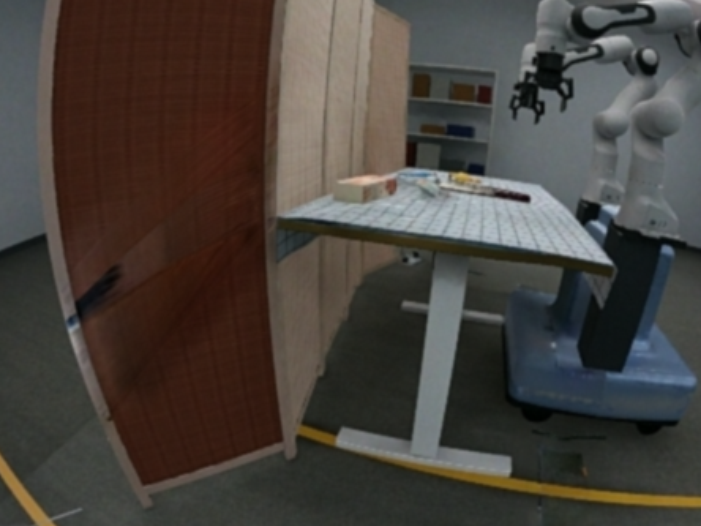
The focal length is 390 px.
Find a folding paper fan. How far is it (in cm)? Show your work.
Position in the image: (493, 191)
Endpoints: (443, 183), (530, 200)
Apparent size = sqrt((530 - 443)**2 + (200 - 183)**2) = 89 px
True size ~ 31.2 cm
Depth = focal length * true size / apparent size = 390 * 31.2 / 89 = 136.7 cm
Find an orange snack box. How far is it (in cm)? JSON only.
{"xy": [381, 188], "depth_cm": 104.6}
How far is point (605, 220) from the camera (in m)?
1.26
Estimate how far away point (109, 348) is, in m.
0.67
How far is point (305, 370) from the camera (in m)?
1.25
